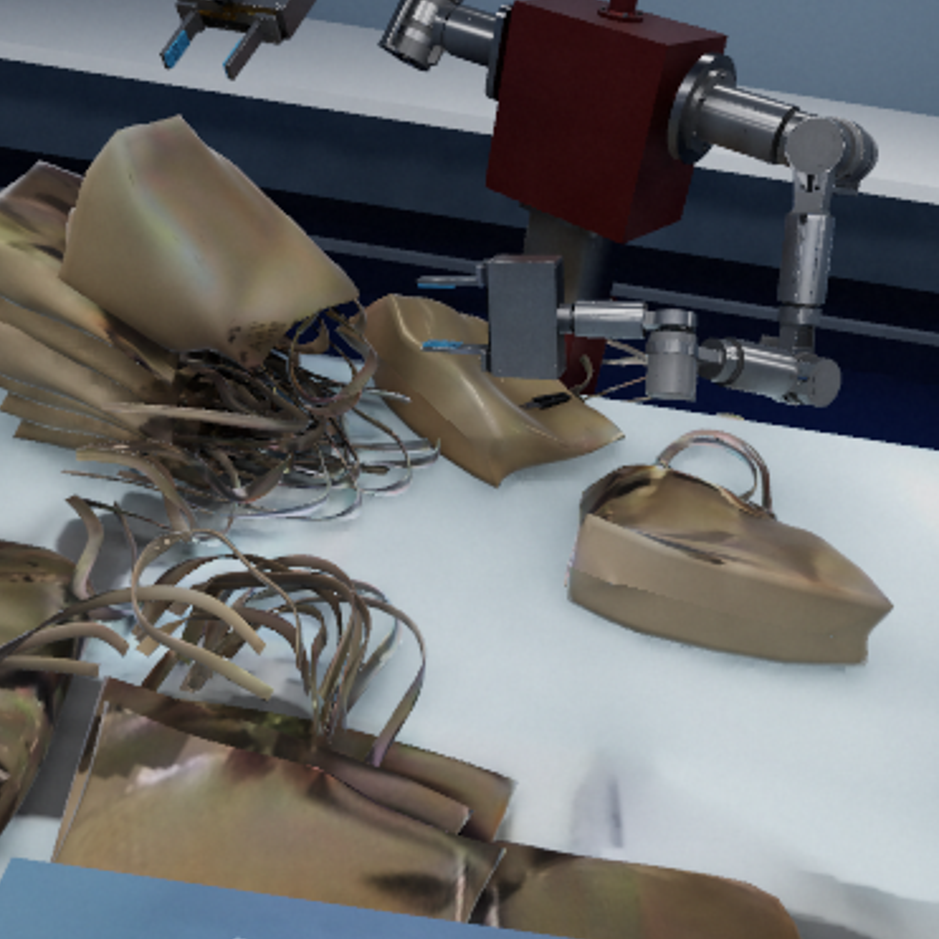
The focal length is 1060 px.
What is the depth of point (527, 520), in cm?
139.8
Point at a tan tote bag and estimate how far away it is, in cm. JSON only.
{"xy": [163, 221], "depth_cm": 113.2}
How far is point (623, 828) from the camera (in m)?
1.00
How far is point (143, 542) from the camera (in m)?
1.26
